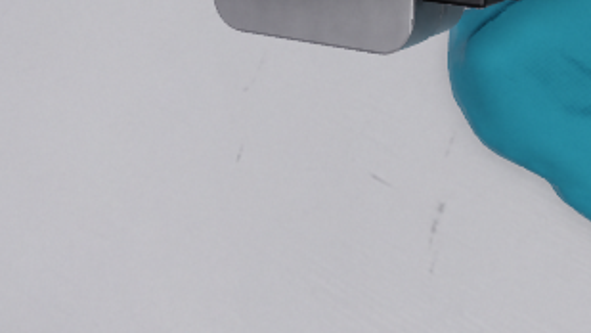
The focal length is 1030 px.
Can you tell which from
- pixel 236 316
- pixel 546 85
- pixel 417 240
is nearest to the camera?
pixel 546 85

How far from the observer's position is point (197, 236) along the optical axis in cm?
53.2

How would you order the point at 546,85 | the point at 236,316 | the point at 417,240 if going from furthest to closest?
1. the point at 236,316
2. the point at 417,240
3. the point at 546,85

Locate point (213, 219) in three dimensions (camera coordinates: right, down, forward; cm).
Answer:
(-4.1, 2.6, 52.6)

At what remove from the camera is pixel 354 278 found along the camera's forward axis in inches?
19.34

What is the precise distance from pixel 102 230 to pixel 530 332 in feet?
0.776

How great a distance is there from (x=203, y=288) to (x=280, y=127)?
0.096 metres

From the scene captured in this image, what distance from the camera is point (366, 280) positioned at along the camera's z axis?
48.8cm

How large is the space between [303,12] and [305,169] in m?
0.314

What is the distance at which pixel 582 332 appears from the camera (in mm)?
440

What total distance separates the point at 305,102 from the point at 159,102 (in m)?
0.084

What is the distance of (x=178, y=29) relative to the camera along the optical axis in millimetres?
521

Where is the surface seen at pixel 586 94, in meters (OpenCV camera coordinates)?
(0.120, -0.029, 0.419)

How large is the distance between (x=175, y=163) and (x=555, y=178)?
0.653ft

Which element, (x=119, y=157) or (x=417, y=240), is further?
(x=119, y=157)

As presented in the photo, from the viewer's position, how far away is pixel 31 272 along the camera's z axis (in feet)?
1.939

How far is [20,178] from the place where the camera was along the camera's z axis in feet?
1.923

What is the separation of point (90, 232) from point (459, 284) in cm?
21.0

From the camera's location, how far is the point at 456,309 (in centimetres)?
46.8

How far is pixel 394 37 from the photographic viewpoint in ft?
0.576

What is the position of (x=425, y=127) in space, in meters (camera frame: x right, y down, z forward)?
(0.059, -0.018, 0.463)

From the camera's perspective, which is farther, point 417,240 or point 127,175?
point 127,175

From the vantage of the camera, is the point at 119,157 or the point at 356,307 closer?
the point at 356,307
